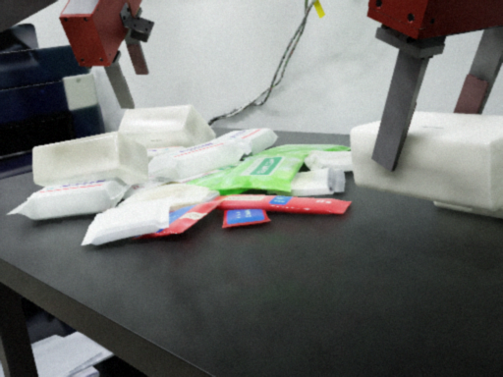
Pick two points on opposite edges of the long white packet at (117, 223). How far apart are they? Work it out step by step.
Actual size ≈ 8.8 cm
Endpoints: (87, 230), (168, 212)
Apparent size = √((168 − 87)² + (230 − 212)²) = 83 px
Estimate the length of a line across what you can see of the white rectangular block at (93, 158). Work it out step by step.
Actual size ≈ 14.2 cm
Endpoints: (32, 160), (147, 157)
Apparent size = √((147 − 32)² + (160 − 157)²) = 115 px
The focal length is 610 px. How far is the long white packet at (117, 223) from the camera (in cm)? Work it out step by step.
Depth = focal length × actual size ÷ apparent size = 610 × 8.8 ÷ 83 = 64.7 cm
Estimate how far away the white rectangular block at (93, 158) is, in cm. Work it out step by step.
Depth = focal length × actual size ÷ apparent size = 610 × 14.2 ÷ 115 = 75.3 cm
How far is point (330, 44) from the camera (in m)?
0.995
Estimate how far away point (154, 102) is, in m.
1.442
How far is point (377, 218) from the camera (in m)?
0.575
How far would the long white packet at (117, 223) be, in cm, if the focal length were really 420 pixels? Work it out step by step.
Depth = focal length × actual size ÷ apparent size = 420 × 8.8 ÷ 83 = 44.5 cm
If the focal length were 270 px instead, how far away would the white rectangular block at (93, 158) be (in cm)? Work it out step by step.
Depth = focal length × actual size ÷ apparent size = 270 × 14.2 ÷ 115 = 33.3 cm
